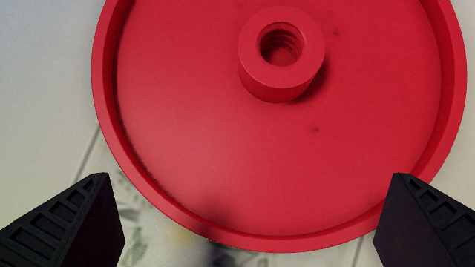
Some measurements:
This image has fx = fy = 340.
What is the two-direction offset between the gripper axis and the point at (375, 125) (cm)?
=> right: 7.2 centimeters and down: 2.5 centimeters
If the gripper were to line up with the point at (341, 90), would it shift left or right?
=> right
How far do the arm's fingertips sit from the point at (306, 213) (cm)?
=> 8.5 centimeters
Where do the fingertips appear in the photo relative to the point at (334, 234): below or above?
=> above
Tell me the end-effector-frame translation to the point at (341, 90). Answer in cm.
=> right: 5.4 centimeters, down: 1.0 centimeters and forward: 9.4 centimeters
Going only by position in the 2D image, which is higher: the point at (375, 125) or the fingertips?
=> the point at (375, 125)
